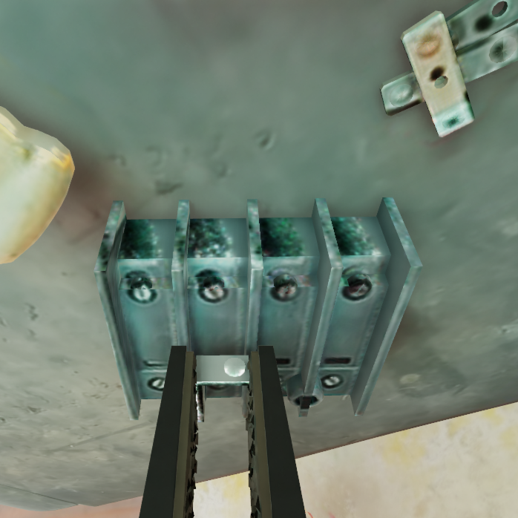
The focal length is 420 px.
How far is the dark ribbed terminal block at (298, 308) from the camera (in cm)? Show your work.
Real size ≈ 8.4 cm
Edge pixels: (103, 310), (406, 307)
Apparent size = √((406 − 103)² + (310 − 307)²) = 303 px
Depth = focal length × real size ÷ apparent size = 420 × 8.4 ÷ 303 = 11.6 cm
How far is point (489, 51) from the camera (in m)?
0.093
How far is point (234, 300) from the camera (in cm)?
12.4
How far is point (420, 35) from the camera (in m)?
0.088
